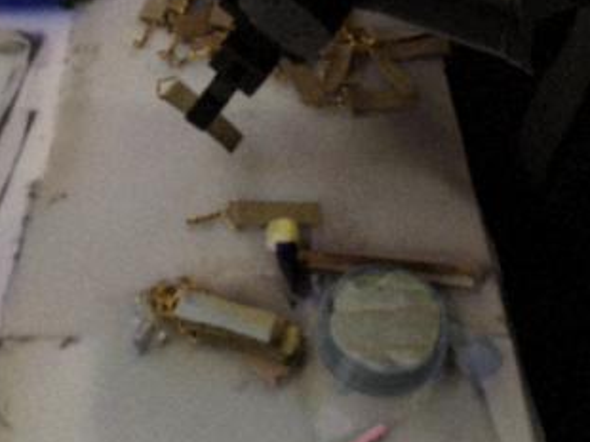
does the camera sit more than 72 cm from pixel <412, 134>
yes
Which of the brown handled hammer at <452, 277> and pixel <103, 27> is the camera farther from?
That's pixel <103, 27>.
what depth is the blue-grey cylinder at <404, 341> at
About 72.2 cm from the camera.
